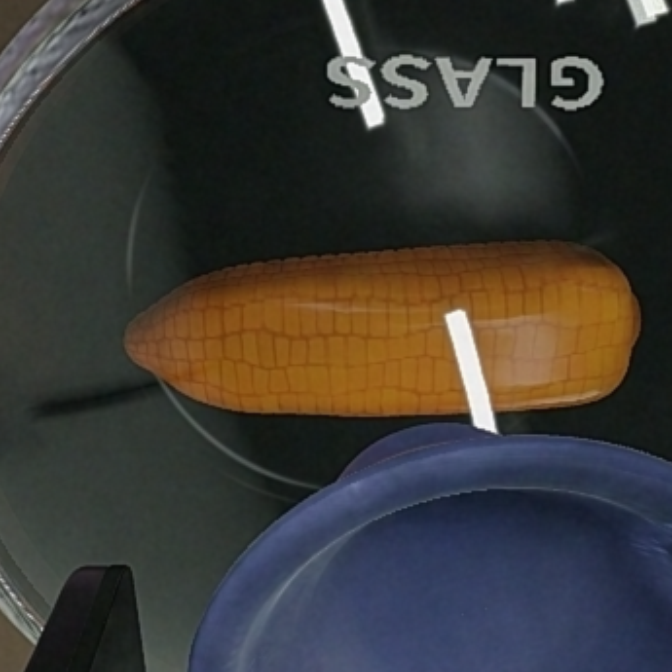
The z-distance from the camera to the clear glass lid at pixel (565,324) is 8.1 cm.
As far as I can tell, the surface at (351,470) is 8.2 cm from the camera.
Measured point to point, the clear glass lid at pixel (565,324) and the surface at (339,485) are 4.3 cm apart.
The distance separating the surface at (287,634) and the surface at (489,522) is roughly 2.6 cm.
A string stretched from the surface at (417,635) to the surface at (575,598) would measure 1.9 cm.
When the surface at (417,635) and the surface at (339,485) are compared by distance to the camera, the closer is the surface at (339,485).
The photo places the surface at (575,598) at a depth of 7.5 cm.
